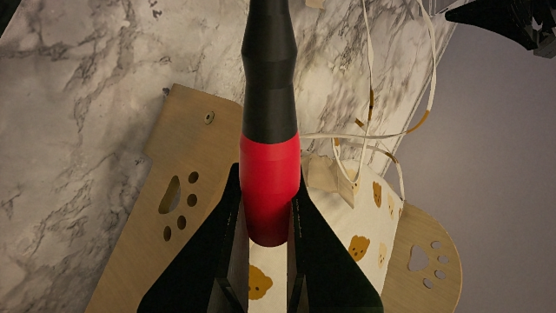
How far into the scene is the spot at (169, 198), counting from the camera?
Close to 0.304 m.
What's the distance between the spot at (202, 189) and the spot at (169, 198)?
My estimate is 0.060 m.
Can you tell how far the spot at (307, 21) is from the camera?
0.466 m.
